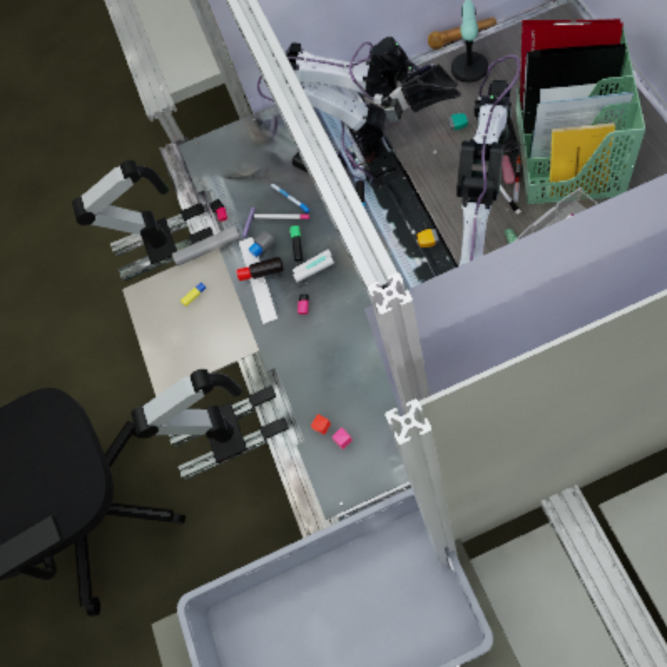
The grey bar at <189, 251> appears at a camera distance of 7.0 feet.
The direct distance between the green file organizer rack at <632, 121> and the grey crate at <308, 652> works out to 4.7 feet.
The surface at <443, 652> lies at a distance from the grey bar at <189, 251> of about 3.9 feet.
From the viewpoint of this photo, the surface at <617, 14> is 7.0 feet away.
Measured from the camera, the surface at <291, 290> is 6.7 feet away.
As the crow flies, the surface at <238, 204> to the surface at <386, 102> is 1.9 feet.
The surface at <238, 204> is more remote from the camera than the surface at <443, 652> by 1.9 feet.
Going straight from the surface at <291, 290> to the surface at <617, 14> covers 4.0 feet.
